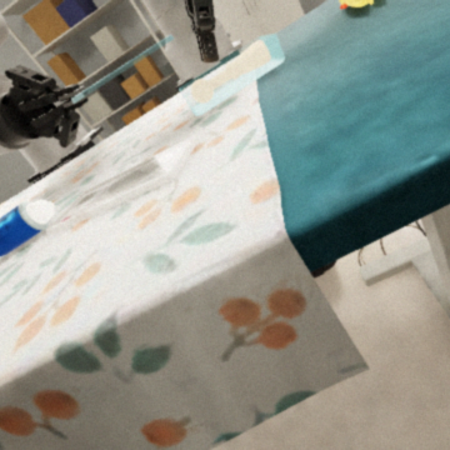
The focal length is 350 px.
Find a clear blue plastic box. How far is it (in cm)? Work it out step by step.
Location: (253, 65)
Edge pixels: (187, 103), (279, 43)
Size in pixels = √((279 − 187)² + (103 − 43)²) = 110 px
Real size ≈ 13.9 cm
Depth = focal length × real size ÷ size in pixels = 350 × 13.9 ÷ 110 = 44.2 cm
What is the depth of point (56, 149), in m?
0.93
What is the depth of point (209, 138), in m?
0.36
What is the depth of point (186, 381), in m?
0.20
